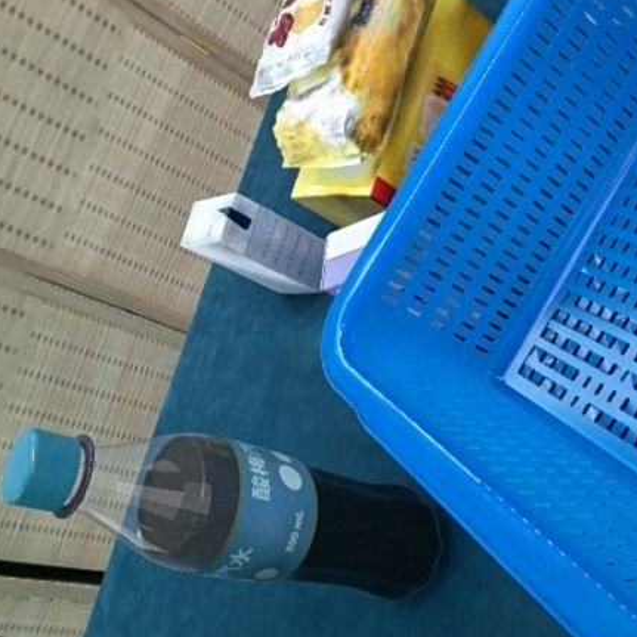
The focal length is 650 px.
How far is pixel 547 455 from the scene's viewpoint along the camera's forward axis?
30.4cm

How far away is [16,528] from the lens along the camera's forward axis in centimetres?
108.5

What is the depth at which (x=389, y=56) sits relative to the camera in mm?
426

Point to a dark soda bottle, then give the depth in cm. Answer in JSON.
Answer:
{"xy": [178, 513], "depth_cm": 26.6}

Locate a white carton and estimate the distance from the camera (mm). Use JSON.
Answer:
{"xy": [285, 263], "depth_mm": 508}

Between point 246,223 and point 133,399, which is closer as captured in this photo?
point 246,223

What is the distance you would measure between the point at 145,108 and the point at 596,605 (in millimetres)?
1063

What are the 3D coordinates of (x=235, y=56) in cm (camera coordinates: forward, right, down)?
(116.0, -15.1, -47.6)

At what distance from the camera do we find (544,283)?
37.5 centimetres

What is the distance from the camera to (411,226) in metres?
0.34

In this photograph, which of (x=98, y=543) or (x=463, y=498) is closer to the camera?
(x=463, y=498)

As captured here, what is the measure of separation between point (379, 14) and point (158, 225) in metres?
0.80

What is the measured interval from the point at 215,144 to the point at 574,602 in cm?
108.5

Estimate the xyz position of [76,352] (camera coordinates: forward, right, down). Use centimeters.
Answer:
(110.8, -41.8, 5.8)

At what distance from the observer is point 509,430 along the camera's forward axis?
31.8 cm

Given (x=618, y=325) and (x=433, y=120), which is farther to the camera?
(x=433, y=120)

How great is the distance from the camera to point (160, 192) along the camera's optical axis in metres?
1.14

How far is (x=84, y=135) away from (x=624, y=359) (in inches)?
37.38

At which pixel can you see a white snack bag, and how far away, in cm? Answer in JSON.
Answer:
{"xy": [306, 21], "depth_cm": 42.3}

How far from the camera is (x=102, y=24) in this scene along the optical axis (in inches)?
40.21

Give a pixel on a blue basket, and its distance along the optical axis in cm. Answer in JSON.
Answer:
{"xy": [374, 346], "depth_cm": 34.7}
